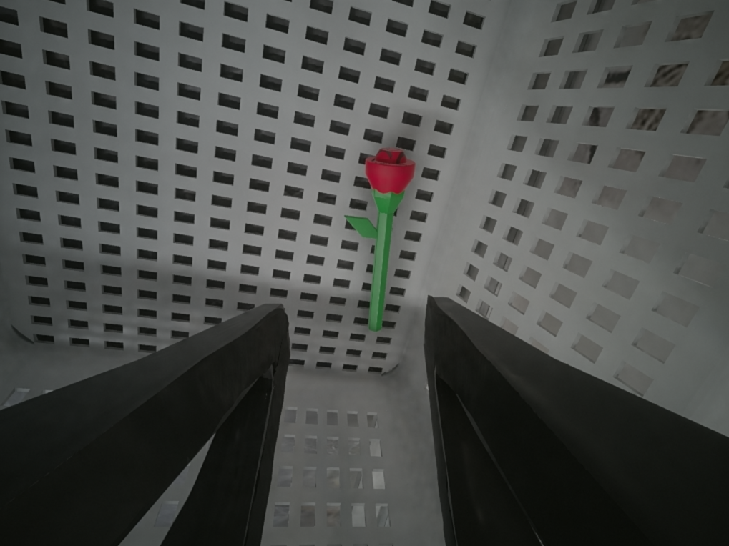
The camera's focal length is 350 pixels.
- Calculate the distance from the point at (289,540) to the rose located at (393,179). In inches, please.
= 5.4
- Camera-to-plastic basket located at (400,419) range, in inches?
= 7.0
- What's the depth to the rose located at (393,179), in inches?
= 5.0
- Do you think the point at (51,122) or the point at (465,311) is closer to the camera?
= point at (465,311)
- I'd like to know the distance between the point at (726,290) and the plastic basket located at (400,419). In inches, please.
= 5.4
